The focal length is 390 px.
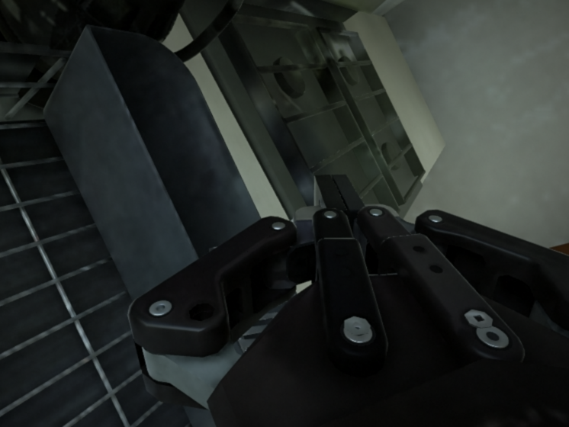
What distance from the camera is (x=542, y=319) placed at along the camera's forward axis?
0.328ft

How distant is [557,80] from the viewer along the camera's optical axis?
156.7 centimetres

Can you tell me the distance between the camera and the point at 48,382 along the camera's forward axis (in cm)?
25.3

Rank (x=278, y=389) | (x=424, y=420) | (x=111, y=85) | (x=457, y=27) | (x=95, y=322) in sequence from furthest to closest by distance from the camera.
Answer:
(x=457, y=27) → (x=95, y=322) → (x=111, y=85) → (x=278, y=389) → (x=424, y=420)

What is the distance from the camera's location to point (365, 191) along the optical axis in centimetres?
77.8

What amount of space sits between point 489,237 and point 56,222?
318mm

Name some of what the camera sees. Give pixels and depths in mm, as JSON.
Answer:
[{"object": "dish rack cutlery holder", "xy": [165, 126], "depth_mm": 335}]

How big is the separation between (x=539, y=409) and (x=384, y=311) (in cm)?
5.1

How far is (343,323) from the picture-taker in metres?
0.079

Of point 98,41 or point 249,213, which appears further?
point 249,213

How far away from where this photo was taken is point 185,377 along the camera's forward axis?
3.40 inches

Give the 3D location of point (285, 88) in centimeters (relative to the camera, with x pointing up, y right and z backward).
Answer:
(23.4, 0.2, -72.8)

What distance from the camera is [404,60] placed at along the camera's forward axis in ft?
5.819

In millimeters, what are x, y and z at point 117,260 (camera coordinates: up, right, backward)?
(-37, -133, -308)

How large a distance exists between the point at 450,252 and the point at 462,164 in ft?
6.203

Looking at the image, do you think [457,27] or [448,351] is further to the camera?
[457,27]

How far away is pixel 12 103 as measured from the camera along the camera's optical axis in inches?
13.64

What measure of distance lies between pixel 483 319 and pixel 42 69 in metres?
0.389
